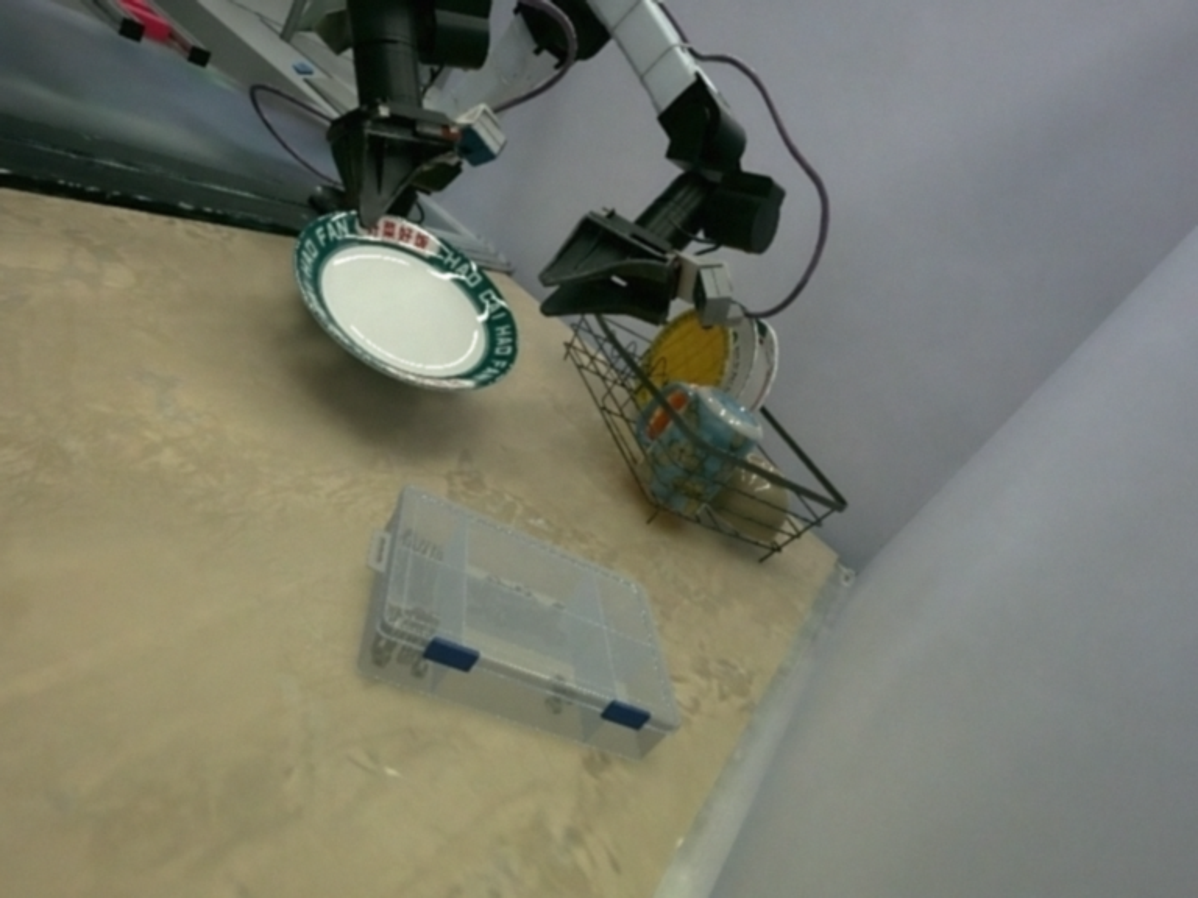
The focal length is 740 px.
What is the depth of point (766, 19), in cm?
105.2
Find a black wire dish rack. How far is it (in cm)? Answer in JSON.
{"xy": [645, 381], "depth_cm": 78.7}
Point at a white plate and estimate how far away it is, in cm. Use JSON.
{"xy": [398, 282], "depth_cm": 65.2}
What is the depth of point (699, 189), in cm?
73.9
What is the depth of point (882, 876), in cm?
26.5
